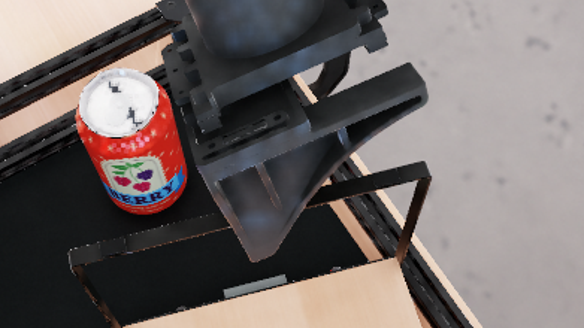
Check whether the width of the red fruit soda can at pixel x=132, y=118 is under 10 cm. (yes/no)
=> Yes
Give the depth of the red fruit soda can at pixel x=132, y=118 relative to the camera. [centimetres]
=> 53.1
